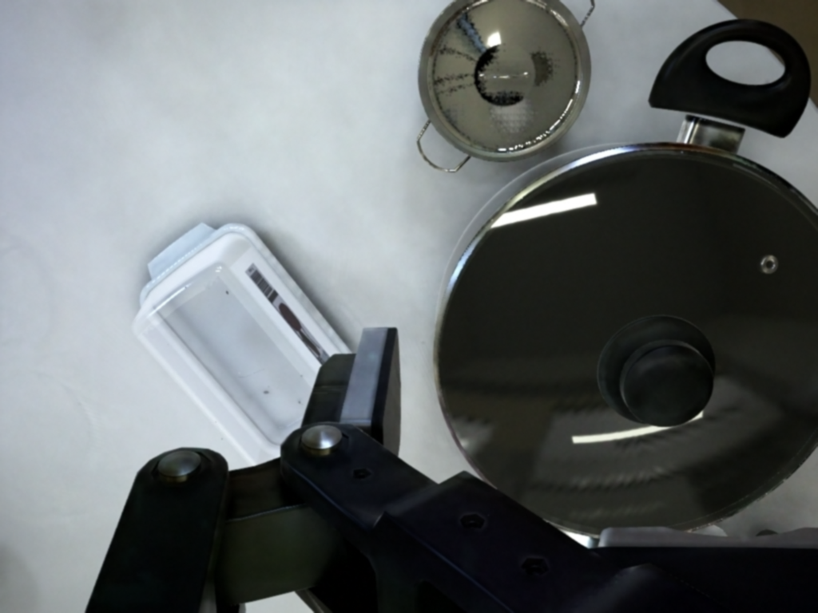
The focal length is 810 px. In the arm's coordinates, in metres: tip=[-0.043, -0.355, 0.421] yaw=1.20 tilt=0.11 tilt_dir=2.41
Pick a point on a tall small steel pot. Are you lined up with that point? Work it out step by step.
Tall small steel pot: pixel (585, 86)
Going straight down, the gripper lands at: (486, 151)
Error right in the picture ~ 0.057 m
Error up in the picture ~ 0.036 m
Picture right, in the arm's axes = (cos(yaw), sin(yaw)) = (cos(1.20), sin(1.20)) = (0.362, 0.932)
Picture up, in the arm's axes = (-sin(yaw), cos(yaw)) = (-0.932, 0.362)
Move = error right * picture right + error up * picture up = 0.057 * (0.362, 0.932) + 0.036 * (-0.932, 0.362) = (-0.013, 0.066) m
Goal = tip + move = (-0.043, -0.355) + (-0.013, 0.066) = (-0.056, -0.289) m
Length of the move = sqrt((-0.013)**2 + 0.066**2) = 0.067 m
Lined up (within 0.02 m)? 0.067 >= 0.02, so no
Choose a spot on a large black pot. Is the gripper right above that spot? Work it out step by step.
Large black pot: pixel (683, 69)
Going straight down, the gripper lands at: (486, 151)
Error right in the picture ~ 0.099 m
Error up in the picture ~ 0.046 m
Picture right, in the arm's axes = (cos(yaw), sin(yaw)) = (cos(1.20), sin(1.20)) = (0.362, 0.932)
Picture up, in the arm's axes = (-sin(yaw), cos(yaw)) = (-0.932, 0.362)
Move = error right * picture right + error up * picture up = 0.099 * (0.362, 0.932) + 0.046 * (-0.932, 0.362) = (-0.007, 0.109) m
Goal = tip + move = (-0.043, -0.355) + (-0.007, 0.109) = (-0.050, -0.246) m
Length of the move = sqrt((-0.007)**2 + 0.109**2) = 0.109 m
Lined up (within 0.02 m)? 0.109 >= 0.02, so no
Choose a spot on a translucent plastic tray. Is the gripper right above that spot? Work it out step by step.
Translucent plastic tray: pixel (169, 264)
Going straight down, the gripper lands at: (486, 151)
Error right in the picture ~ -0.210 m
Error up in the picture ~ -0.080 m
Picture right, in the arm's axes = (cos(yaw), sin(yaw)) = (cos(1.20), sin(1.20)) = (0.362, 0.932)
Picture up, in the arm's axes = (-sin(yaw), cos(yaw)) = (-0.932, 0.362)
Move = error right * picture right + error up * picture up = -0.210 * (0.362, 0.932) + (-0.080) * (-0.932, 0.362) = (-0.001, -0.225) m
Goal = tip + move = (-0.043, -0.355) + (-0.001, -0.225) = (-0.044, -0.580) m
Length of the move = sqrt((-0.001)**2 + (-0.225)**2) = 0.225 m
Lined up (within 0.02 m)? 0.225 >= 0.02, so no
